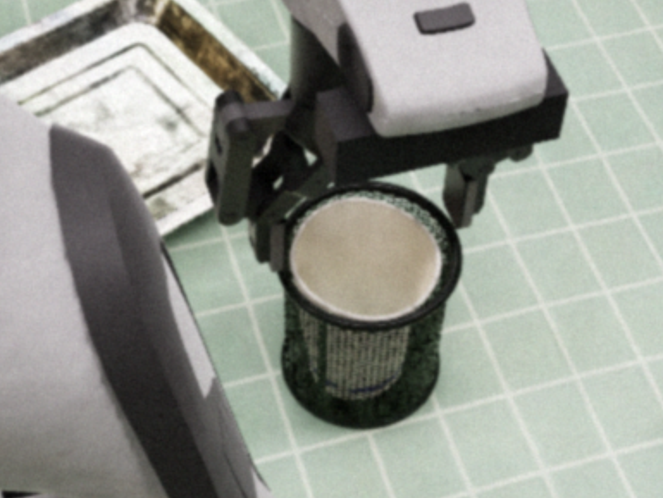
In camera coordinates, point (131, 87) has a depth of 91 cm.
The 3D distance between the black mesh pen holder near (410, 392) and point (131, 87) comes to 28 cm.
The black mesh pen holder near (410, 392) is farther from the camera than point (90, 398) by 46 cm.
In terms of distance to the camera, between point (214, 428) and point (426, 240) the larger belongs to point (426, 240).
Measured in 3D, the distance from point (426, 240) to point (214, 428) is 40 cm.
Relative to the camera, point (350, 33) sits at a depth of 52 cm.
The distance separating point (124, 192) and point (326, 231) is roughly 44 cm.
Measured in 3D, the distance from point (350, 33) to point (90, 398) is 26 cm.
